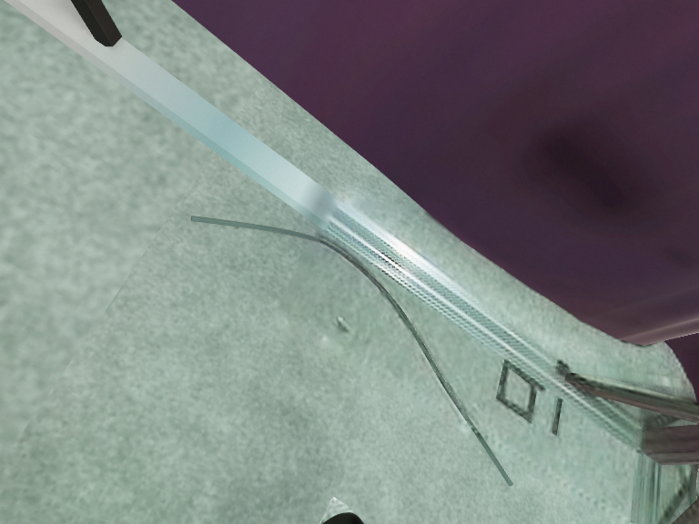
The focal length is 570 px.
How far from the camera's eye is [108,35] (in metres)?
1.190

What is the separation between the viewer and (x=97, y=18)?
3.802ft

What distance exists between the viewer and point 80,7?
114.5 cm

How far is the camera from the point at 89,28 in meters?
1.184

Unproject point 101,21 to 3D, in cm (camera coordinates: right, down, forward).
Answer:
(-50.9, -49.4, 116.8)

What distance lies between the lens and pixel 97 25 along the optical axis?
1.168 meters

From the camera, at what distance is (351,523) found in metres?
0.113

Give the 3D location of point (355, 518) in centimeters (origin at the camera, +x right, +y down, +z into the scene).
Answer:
(0.1, 5.2, 11.5)

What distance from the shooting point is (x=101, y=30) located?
46.33 inches

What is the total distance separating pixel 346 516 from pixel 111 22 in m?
1.308

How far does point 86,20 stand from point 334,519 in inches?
51.15

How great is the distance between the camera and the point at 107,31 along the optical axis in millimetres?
1187

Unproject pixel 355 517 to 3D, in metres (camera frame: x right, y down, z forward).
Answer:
(0.001, 0.052, 0.115)

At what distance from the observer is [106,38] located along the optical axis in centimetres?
119.2

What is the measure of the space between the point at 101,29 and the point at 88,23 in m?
0.028
